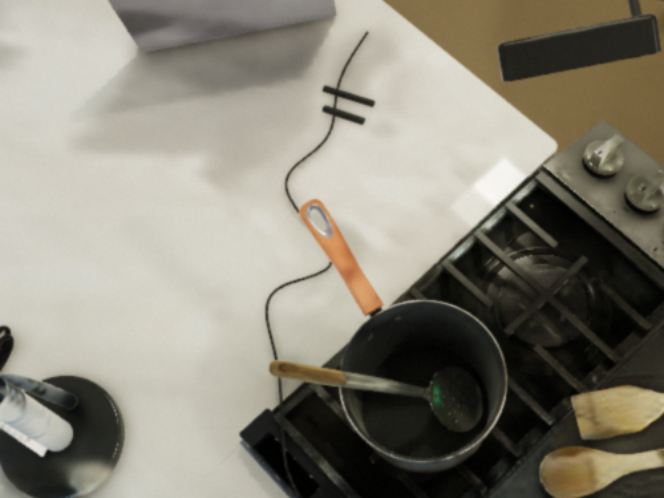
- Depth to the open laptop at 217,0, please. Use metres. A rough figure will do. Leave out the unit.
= 1.5
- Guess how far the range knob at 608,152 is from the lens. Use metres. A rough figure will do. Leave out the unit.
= 1.4
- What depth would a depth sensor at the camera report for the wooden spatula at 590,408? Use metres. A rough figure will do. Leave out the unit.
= 1.3
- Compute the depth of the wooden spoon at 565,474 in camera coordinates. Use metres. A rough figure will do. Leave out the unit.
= 1.3
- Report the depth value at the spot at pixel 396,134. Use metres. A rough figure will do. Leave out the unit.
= 1.5
